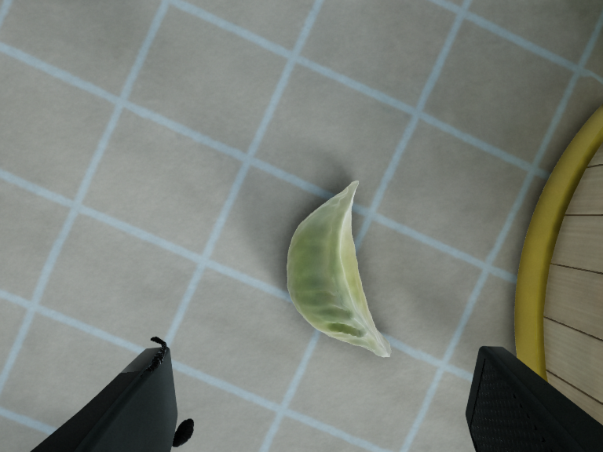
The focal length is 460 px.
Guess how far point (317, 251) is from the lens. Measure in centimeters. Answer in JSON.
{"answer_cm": 14.1}
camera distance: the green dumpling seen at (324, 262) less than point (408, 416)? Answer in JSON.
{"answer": true}
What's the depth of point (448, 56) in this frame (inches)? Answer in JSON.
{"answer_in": 6.3}
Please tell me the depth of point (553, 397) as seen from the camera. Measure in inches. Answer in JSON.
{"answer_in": 3.1}
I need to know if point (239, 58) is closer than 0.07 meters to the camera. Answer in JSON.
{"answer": false}
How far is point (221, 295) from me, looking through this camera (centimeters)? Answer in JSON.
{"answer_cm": 16.2}
